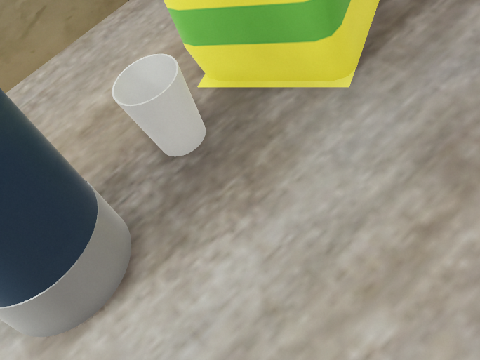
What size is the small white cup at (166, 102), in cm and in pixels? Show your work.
Actual size ≈ 5.7 cm
Edge pixels: (130, 64), (202, 140)
Apparent size = √((202 − 130)² + (140 − 64)²) = 105 px
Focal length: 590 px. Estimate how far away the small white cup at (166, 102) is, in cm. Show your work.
Distance from the camera = focal length × actual size / apparent size = 590 × 5.7 / 105 = 32.0 cm
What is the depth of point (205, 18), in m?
0.321
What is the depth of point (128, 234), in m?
0.308
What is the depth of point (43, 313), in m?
0.270
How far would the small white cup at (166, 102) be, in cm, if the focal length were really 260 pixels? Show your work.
Distance from the camera = focal length × actual size / apparent size = 260 × 5.7 / 105 = 14.1 cm
